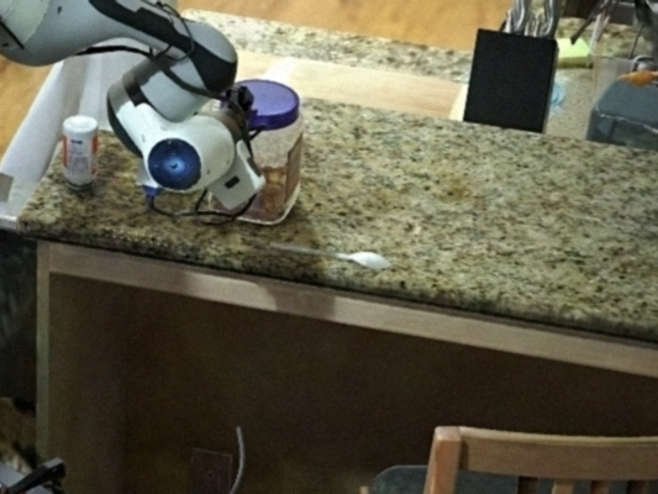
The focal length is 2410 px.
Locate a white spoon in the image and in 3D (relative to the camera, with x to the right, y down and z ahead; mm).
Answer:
(383, 263), at (76, 23, 3371)

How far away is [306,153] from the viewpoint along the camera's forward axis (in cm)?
363.7

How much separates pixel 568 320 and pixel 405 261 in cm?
24.9

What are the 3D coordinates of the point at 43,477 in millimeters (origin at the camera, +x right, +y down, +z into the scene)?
(-383, 309, 3230)

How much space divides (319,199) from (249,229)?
0.450ft

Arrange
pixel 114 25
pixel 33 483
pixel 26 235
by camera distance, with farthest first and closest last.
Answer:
1. pixel 26 235
2. pixel 33 483
3. pixel 114 25

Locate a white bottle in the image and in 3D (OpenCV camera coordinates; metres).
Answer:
[77,138], at (-0.360, -0.154, 3.437)

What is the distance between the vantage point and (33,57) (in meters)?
2.910

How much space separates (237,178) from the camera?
316.5 cm

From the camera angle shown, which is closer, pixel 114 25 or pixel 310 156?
pixel 114 25

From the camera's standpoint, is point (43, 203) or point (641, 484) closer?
point (641, 484)

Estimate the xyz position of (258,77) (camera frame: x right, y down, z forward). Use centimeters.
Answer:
(-11.8, -28.5, 403.4)

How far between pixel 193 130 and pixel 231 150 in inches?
3.72

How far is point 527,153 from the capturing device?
368.3cm

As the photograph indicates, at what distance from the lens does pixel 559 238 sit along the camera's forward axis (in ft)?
11.392

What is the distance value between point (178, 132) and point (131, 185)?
1.643 feet

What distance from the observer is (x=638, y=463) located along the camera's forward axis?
9.661 ft

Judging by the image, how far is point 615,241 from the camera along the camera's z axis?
3.477 meters

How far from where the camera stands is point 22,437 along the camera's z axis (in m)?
4.115
